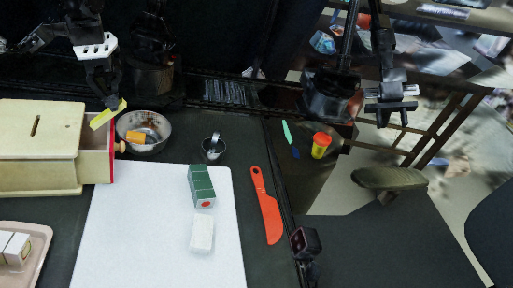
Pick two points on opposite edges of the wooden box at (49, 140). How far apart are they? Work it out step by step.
Actual size ≈ 18.1 cm
Opposite edges: (49, 101), (49, 196)
Size in the image = 196 - 101 = 95 px
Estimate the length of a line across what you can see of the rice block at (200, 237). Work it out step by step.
Actual size ≈ 7.4 cm
Opposite edges: (198, 254), (205, 214)
Size in the image = √((205 - 198)² + (254 - 214)²) = 41 px
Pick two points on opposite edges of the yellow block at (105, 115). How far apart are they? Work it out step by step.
Actual size ≈ 7.8 cm
Opposite edges: (90, 127), (126, 101)
Size in the image = √((126 - 90)² + (127 - 101)²) = 44 px
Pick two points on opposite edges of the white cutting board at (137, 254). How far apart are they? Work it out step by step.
Actual size ≈ 27.7 cm
Opposite edges: (77, 256), (241, 251)
Size in the image = √((241 - 77)² + (256 - 251)²) = 164 px
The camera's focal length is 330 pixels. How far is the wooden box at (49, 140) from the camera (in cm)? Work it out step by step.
Depth = focal length · actual size / size in the image = 330 · 18.1 / 95 = 62.9 cm
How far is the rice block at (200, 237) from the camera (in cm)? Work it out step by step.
Depth = focal length · actual size / size in the image = 330 · 7.4 / 41 = 59.6 cm
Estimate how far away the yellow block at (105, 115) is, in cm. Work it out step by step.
Depth = focal length · actual size / size in the image = 330 · 7.8 / 44 = 58.5 cm
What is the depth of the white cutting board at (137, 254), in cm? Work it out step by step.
Depth = focal length · actual size / size in the image = 330 · 27.7 / 164 = 55.7 cm
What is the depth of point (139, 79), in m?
0.81
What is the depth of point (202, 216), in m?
0.62
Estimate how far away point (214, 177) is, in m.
0.72
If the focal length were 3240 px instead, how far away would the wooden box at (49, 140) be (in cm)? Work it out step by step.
Depth = focal length · actual size / size in the image = 3240 · 18.1 / 95 = 617.3 cm
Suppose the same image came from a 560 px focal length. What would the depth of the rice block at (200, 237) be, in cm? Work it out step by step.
Depth = focal length · actual size / size in the image = 560 · 7.4 / 41 = 101.1 cm
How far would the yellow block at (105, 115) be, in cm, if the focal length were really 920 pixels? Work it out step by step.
Depth = focal length · actual size / size in the image = 920 · 7.8 / 44 = 163.1 cm
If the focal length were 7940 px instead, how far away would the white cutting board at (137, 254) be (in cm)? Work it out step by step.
Depth = focal length · actual size / size in the image = 7940 · 27.7 / 164 = 1341.1 cm
